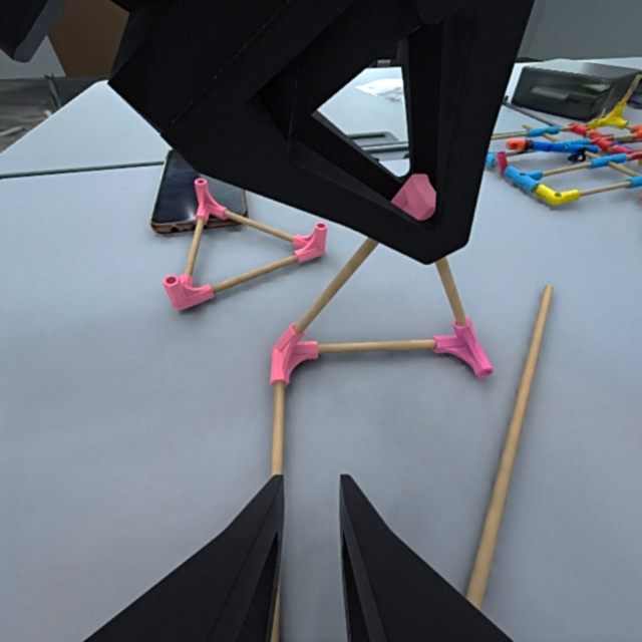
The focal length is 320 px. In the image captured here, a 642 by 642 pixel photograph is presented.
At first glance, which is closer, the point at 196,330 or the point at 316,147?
the point at 316,147

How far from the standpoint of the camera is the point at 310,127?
0.099 metres

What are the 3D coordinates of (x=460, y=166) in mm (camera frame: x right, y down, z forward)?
(33, -36, 76)

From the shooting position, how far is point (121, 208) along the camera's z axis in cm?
28.7

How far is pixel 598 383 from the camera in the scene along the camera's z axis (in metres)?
0.163

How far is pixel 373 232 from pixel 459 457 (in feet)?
0.349

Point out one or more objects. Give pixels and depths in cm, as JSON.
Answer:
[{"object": "clear bag", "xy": [376, 87], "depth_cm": 59.0}, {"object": "wooden stick", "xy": [479, 568], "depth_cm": 10.8}]

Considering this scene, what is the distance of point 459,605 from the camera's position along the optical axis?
44mm

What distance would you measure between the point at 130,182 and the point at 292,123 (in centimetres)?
33.6

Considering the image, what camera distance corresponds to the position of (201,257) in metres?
0.236

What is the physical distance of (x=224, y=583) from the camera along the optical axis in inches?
1.89

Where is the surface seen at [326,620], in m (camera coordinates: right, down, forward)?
(0.002, 0.096, 0.103)

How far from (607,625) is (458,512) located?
0.162 ft

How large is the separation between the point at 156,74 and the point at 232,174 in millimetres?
18

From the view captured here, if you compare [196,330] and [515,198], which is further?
[515,198]

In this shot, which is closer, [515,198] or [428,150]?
[428,150]

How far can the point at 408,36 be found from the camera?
84 millimetres

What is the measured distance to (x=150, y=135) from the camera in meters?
0.418
